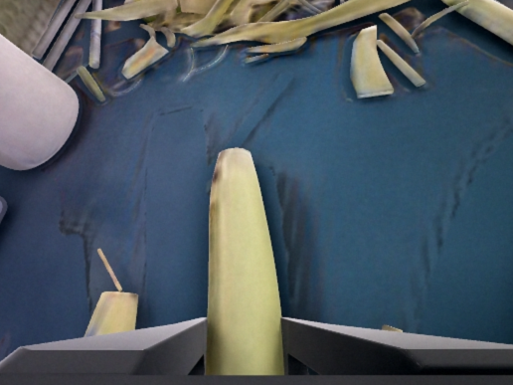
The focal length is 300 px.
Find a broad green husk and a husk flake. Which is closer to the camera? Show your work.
Broad green husk: pixel (239, 305), depth ≈ 10.3 cm
Husk flake: pixel (363, 72), depth ≈ 14.1 cm
Compare the depths: 10.3 < 14.1
Closer to the camera: broad green husk
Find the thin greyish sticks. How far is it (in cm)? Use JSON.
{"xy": [56, 21], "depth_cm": 24.6}
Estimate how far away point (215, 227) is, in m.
0.119
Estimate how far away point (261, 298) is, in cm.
10.4
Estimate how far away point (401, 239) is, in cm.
11.4
